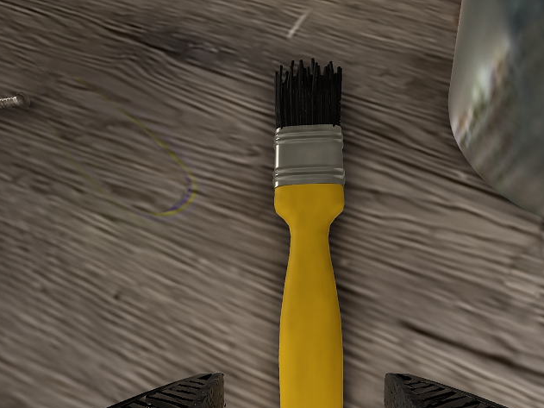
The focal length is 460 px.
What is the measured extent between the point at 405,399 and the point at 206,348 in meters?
0.073

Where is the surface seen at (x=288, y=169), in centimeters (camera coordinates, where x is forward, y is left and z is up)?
(16.9, -0.6, 1.3)

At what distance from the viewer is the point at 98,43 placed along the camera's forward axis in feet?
0.732

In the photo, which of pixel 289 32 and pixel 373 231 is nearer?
pixel 373 231

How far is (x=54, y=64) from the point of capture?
0.218m

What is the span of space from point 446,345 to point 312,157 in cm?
8.0

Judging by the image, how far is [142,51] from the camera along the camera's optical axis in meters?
0.219

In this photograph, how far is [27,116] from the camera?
0.665ft

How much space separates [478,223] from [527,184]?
0.074 ft

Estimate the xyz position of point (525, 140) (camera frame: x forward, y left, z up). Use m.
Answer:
(0.139, -0.079, 0.020)

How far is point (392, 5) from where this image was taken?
0.228m

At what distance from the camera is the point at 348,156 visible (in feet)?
0.607

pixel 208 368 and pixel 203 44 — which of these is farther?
pixel 203 44

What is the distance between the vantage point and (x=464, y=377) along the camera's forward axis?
14.2cm

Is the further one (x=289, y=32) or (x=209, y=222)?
(x=289, y=32)

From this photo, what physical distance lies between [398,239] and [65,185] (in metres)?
0.131

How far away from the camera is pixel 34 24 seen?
9.12 inches
